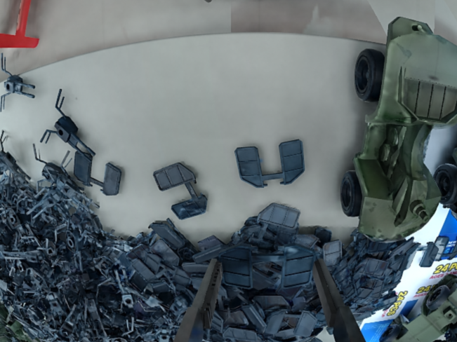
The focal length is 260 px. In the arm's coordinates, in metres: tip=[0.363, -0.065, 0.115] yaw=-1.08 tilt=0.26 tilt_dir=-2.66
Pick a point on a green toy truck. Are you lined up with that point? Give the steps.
Green toy truck: at (436, 315)
Spot straight below the gripper: (266, 188)
Offset right in the picture ≈ 0.277 m
Offset up in the picture ≈ -0.207 m
Picture right, in the arm's axes = (cos(yaw), sin(yaw)) = (cos(-1.08), sin(-1.08)) = (0.471, -0.882)
Picture up, in the arm's axes = (-sin(yaw), cos(yaw)) = (0.882, 0.471)
Move = offset right × picture right + offset up × picture up = 0.277 × (0.471, -0.882) + (-0.207) × (0.882, 0.471) = (-0.052, -0.342) m
New position = tip + move = (0.363, -0.065) + (-0.052, -0.342) = (0.311, -0.407) m
Distance to move = √((-0.052)² + (-0.342)²) = 0.346 m
Lined up (within 0.02 m)? 0.346 ≥ 0.02, so no
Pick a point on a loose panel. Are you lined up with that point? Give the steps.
Loose panel: at (168, 179)
Spot straight below the gripper: (266, 188)
Offset right in the picture ≈ -0.100 m
Offset up in the picture ≈ 0.014 m
Picture right, in the arm's axes = (cos(yaw), sin(yaw)) = (cos(-1.08), sin(-1.08)) = (0.471, -0.882)
Picture up, in the arm's axes = (-sin(yaw), cos(yaw)) = (0.882, 0.471)
Move = offset right × picture right + offset up × picture up = -0.100 × (0.471, -0.882) + 0.014 × (0.882, 0.471) = (-0.035, 0.095) m
New position = tip + move = (0.363, -0.065) + (-0.035, 0.095) = (0.328, 0.030) m
Distance to move = √((-0.035)² + 0.095²) = 0.101 m
Lined up (within 0.02 m)? 0.101 ≥ 0.02, so no
